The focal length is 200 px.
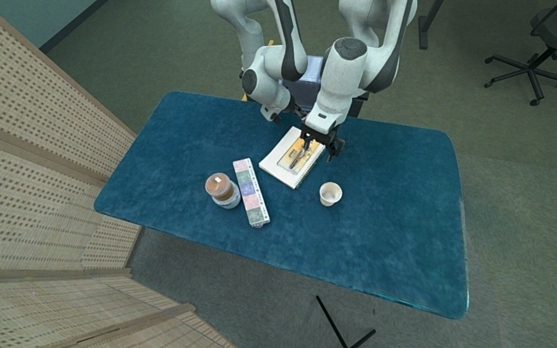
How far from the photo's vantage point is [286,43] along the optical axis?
557 mm

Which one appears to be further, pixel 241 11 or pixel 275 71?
pixel 241 11

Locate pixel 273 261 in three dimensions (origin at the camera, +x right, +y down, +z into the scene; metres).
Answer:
(-0.017, 0.293, 0.680)

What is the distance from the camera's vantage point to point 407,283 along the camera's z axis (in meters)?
0.623

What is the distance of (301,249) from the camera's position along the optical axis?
689 mm

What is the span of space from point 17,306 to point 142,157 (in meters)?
0.625

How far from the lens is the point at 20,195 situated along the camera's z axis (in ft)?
2.707

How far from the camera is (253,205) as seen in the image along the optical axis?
72.4 centimetres

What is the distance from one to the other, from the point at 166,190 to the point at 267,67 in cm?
61.5

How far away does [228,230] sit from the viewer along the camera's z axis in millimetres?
737

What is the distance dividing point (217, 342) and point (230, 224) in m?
0.784

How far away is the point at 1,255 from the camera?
78.7cm

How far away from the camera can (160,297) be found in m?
1.225

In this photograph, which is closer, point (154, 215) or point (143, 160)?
point (154, 215)

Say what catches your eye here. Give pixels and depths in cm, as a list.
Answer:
- white paper cup [331, 193]: 75.6 cm
- white spiral notebook [274, 156]: 85.1 cm
- yellow razor package [292, 161]: 82.6 cm

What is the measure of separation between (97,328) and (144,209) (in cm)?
42.7

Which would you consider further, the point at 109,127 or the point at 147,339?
the point at 109,127

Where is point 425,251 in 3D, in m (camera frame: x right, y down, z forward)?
(0.478, 0.252, 0.657)
